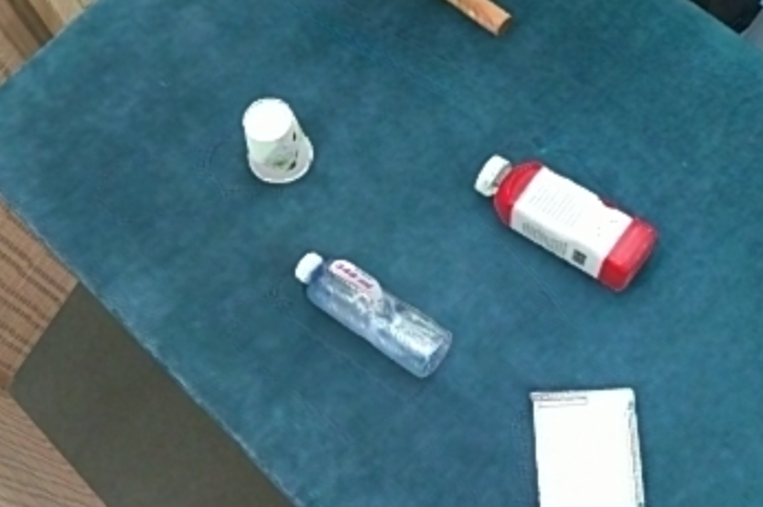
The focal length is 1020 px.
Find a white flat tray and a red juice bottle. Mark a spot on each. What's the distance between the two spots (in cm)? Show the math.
White flat tray: at (607, 486), depth ~ 100.9 cm
Red juice bottle: at (528, 208), depth ~ 105.2 cm
Offset in the image plane ~ 28.9 cm
Depth offset = 105.2 - 100.9 = 4.3 cm
Total distance = sqrt(offset in the image plane**2 + depth offset**2) = sqrt(28.9**2 + 4.3**2) = 29.2 cm
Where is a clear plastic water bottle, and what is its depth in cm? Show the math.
Pixel: (351, 309)
Opposite edges: (310, 268), (440, 359)
Size in the image = sqrt((440 - 310)**2 + (359 - 268)**2) = 159 px
Physical size ~ 16.8 cm
Depth = focal length * physical size / size in the image = 1020 * 16.8 / 159 = 107.8 cm
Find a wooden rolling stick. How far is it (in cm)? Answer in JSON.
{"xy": [475, 1], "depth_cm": 116.9}
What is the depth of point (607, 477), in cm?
101.1
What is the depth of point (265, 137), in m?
1.110
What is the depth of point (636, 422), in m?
1.021
